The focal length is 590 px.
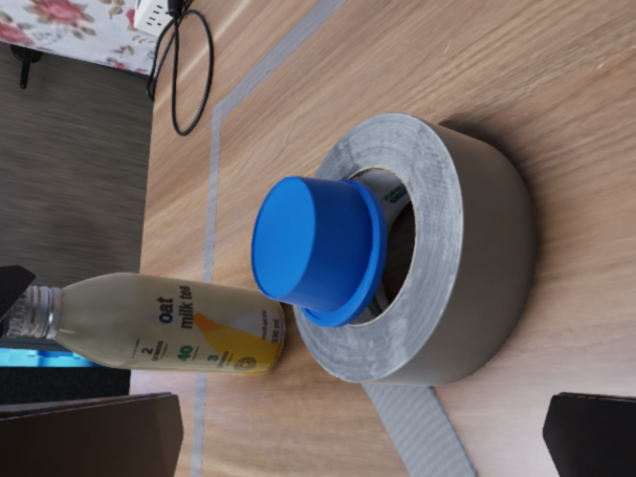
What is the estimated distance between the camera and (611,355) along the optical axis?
0.229 meters

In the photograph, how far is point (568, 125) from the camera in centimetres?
26.3

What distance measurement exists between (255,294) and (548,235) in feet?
0.766

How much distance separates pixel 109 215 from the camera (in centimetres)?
194.8

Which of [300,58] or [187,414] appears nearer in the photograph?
[300,58]

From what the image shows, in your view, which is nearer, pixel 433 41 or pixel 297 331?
pixel 433 41

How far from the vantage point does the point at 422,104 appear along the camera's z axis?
34.8cm

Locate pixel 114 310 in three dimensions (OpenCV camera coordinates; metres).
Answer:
(-0.128, 0.045, 0.367)

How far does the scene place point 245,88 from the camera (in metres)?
0.566

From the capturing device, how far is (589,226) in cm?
24.7

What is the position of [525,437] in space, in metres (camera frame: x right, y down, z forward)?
(0.090, 0.087, 0.254)

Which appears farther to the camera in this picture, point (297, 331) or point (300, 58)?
point (300, 58)

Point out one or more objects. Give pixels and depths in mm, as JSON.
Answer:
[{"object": "blue tapered cylinder", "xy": [288, 238], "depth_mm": 287}, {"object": "grey duct tape", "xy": [421, 166], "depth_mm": 266}, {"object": "bottle", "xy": [116, 311], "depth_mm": 367}]

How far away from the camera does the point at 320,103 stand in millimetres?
446

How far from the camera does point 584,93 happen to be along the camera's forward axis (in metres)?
0.260

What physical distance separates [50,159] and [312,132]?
1.675 metres

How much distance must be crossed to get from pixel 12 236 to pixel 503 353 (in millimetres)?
1801

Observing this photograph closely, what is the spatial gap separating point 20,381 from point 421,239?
1693 millimetres
